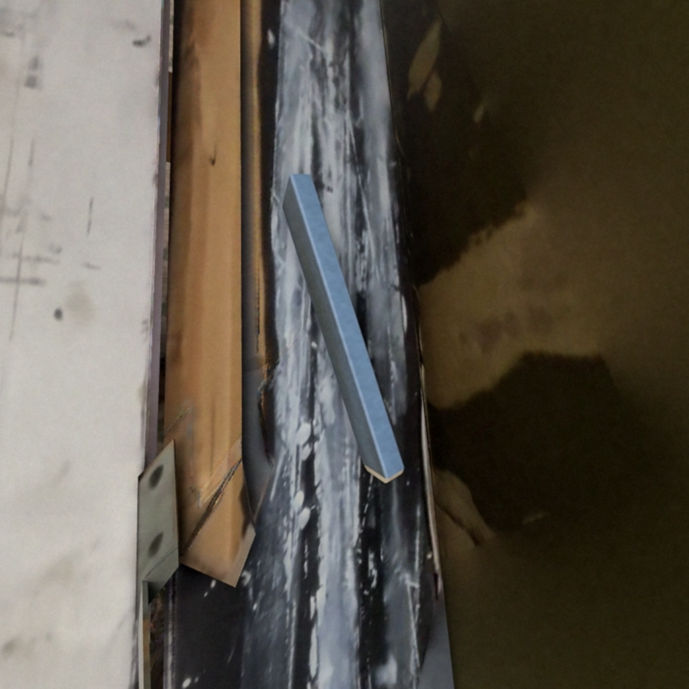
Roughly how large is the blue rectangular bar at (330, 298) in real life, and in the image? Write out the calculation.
Physical span: about 22.1 cm
Edges: (291, 174), (388, 481)
Span in the image = sqrt((388 - 291)^2 + (481 - 174)^2) = 322 px
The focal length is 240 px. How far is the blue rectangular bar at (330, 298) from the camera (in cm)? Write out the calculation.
Distance = focal length * physical span / span in the image = 240 * 22.1 / 322 = 16.5 cm
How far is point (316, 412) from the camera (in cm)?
18.8
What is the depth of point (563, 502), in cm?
13.7
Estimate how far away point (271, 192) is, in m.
0.20
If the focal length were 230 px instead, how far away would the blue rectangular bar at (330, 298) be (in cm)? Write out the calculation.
Distance = focal length * physical span / span in the image = 230 * 22.1 / 322 = 15.8 cm
